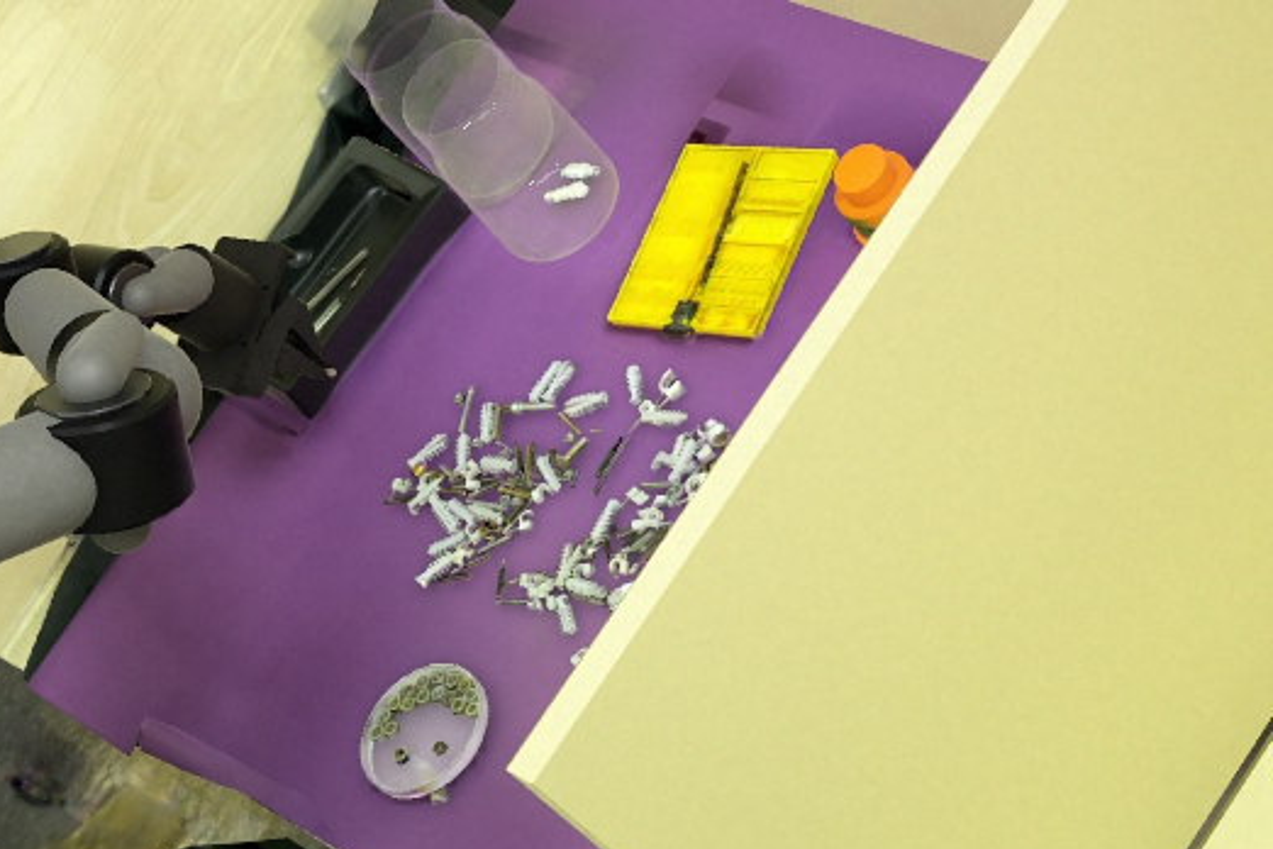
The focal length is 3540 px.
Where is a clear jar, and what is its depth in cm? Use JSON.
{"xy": [530, 157], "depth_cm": 231.1}
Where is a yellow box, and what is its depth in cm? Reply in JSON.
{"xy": [727, 262], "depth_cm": 228.4}
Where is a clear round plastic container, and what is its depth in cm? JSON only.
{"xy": [425, 735], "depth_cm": 222.0}
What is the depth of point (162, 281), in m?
2.192
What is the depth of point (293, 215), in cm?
251.7
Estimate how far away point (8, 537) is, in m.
1.847
